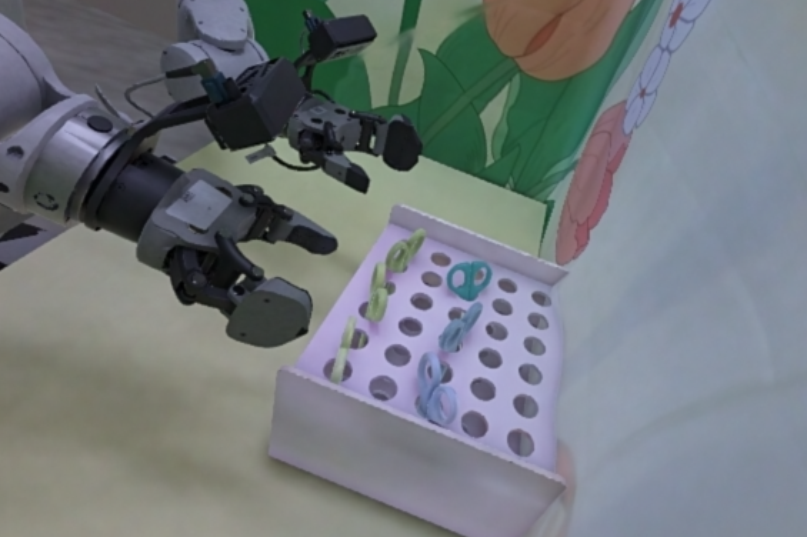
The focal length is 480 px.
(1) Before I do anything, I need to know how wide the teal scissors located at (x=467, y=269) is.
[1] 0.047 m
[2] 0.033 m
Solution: 1
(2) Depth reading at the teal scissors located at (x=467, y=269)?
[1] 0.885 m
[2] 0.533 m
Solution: 2
